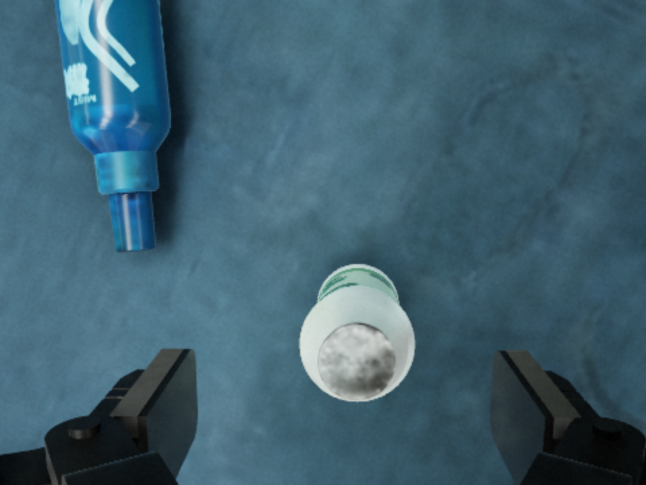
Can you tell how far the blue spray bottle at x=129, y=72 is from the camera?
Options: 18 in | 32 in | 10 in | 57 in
10 in
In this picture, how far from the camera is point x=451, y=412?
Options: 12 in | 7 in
12 in
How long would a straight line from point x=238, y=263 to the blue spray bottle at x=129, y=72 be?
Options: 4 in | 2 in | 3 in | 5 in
4 in
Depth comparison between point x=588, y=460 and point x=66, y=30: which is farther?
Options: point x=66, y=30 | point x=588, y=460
point x=66, y=30
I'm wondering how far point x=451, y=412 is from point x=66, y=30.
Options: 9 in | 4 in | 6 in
9 in
